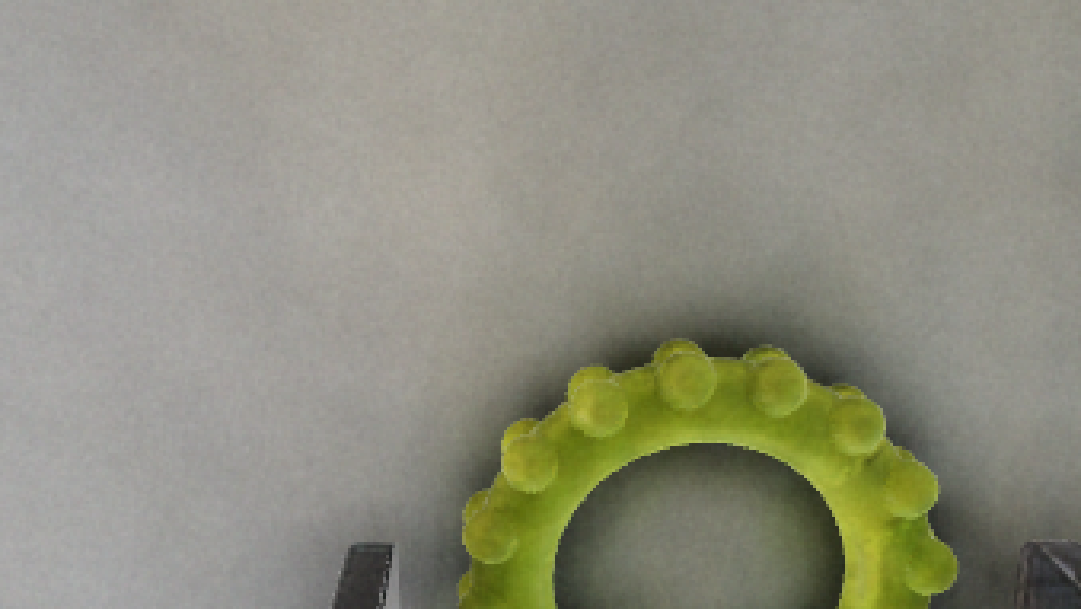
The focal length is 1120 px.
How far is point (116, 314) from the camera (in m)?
0.15
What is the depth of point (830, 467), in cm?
14.6
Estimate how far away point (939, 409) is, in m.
0.16
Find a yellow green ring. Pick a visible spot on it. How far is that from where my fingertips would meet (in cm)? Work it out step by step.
Where the fingertips would meet: at (688, 561), depth: about 16.9 cm
Yellow green ring: at (636, 416), depth: about 14.5 cm
Forward = object depth - fingertip depth = 14.5 - 16.9 = -2.4 cm
Right of the fingertips: about -1.2 cm
Down from the fingertips: about -2.3 cm
Distance = sqrt(forward^2 + right^2 + down^2) = sqrt((-2.4)^2 + (-1.2)^2 + (-2.3)^2) = 3.5 cm
